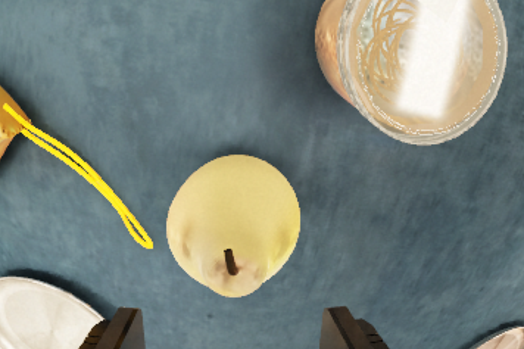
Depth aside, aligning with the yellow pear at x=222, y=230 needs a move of 0.1 in to the left and 1.0 in up.
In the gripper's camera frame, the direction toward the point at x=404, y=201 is up.
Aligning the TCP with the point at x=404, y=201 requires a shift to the right.
